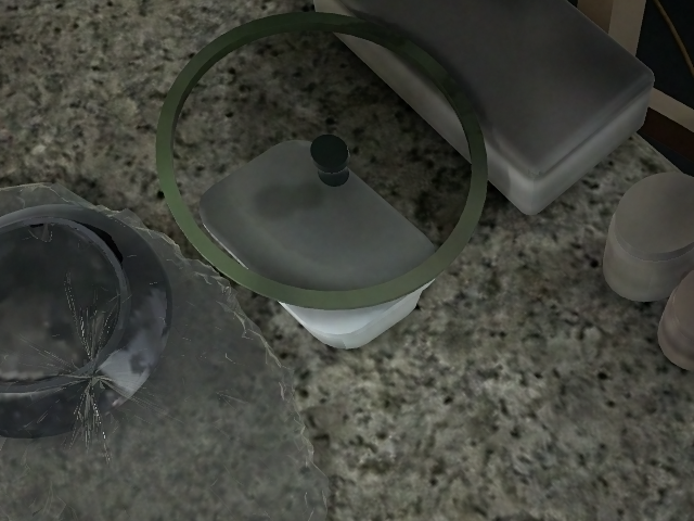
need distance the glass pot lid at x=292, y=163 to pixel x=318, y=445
15.0 cm
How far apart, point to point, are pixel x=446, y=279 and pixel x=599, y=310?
8.6 cm
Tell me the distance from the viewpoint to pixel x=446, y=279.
67.2 cm
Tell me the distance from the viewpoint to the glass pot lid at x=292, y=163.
61.8 cm
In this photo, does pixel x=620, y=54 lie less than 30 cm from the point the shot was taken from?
no
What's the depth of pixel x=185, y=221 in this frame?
61.9 cm
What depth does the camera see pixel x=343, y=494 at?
62.4 cm
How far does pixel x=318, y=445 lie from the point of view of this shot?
63.7 cm
